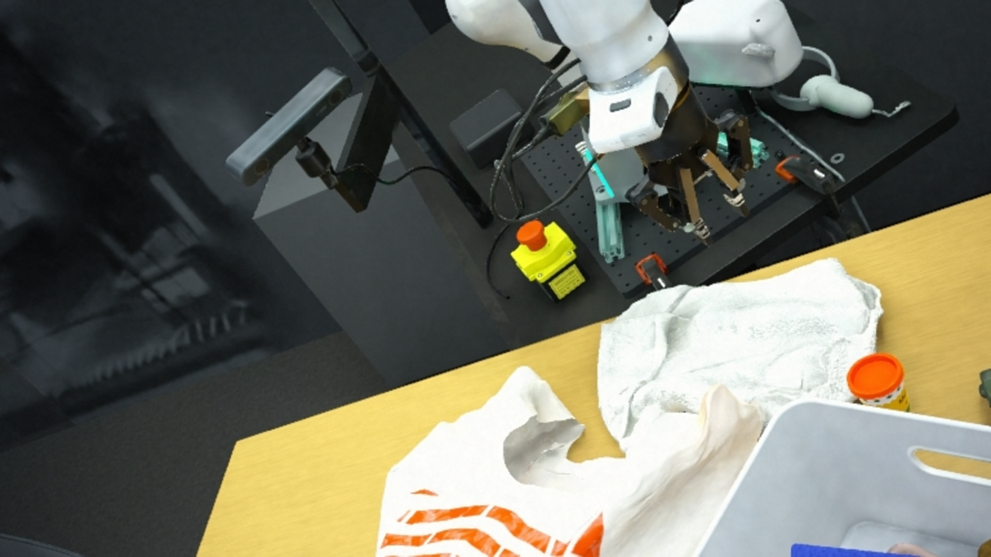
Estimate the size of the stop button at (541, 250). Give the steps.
Real size: about 11.0 cm
Endpoints: (521, 226), (575, 290)
Size in pixels = sqrt((575 - 521)^2 + (290 - 226)^2) = 84 px
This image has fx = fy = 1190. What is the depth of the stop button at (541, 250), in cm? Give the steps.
Depth = focal length * real size / size in pixels = 1190 * 11.0 / 84 = 155.8 cm
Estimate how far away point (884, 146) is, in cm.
146.7
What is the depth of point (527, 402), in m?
1.23
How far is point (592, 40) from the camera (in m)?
1.03
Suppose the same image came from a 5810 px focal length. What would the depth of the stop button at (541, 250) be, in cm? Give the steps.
Depth = focal length * real size / size in pixels = 5810 * 11.0 / 84 = 760.8 cm
